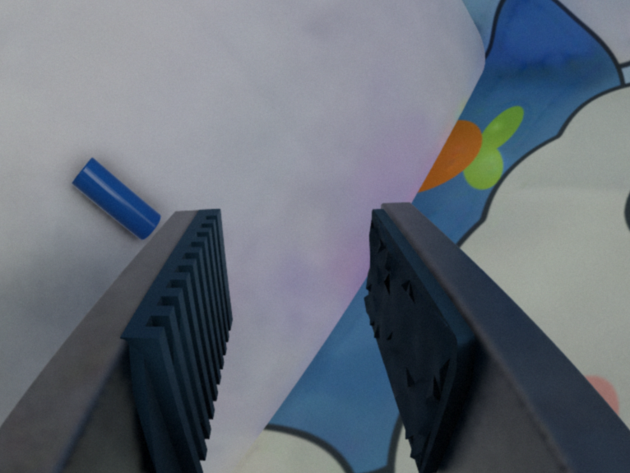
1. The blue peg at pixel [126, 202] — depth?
around 15.0 centimetres
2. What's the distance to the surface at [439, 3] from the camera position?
around 28.3 centimetres
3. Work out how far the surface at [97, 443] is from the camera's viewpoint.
around 2.5 centimetres
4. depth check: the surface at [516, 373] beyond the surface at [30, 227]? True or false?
false
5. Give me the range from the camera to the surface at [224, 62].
around 18.3 centimetres
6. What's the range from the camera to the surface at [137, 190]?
around 16.5 centimetres
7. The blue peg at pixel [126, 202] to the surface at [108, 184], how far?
around 1.1 centimetres
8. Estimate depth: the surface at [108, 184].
around 14.5 centimetres
